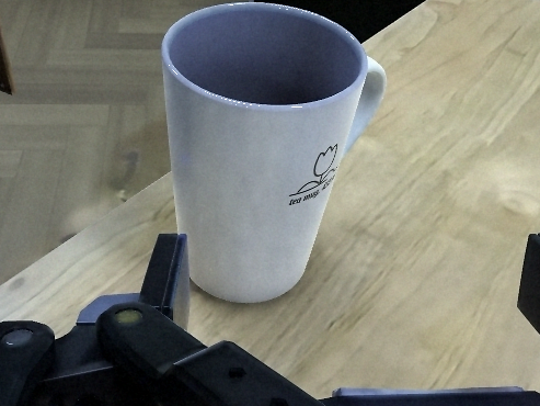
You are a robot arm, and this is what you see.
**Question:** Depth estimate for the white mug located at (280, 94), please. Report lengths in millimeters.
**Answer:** Close to 308 mm.

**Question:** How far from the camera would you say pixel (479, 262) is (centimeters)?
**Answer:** Maybe 35.4 cm.

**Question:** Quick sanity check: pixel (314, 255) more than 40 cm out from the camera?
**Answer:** nope

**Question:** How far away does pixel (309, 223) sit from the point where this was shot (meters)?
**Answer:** About 0.285 m from the camera.

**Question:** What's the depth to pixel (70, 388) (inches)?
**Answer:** About 4.1 in from the camera.

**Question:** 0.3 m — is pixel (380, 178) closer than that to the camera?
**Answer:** nope

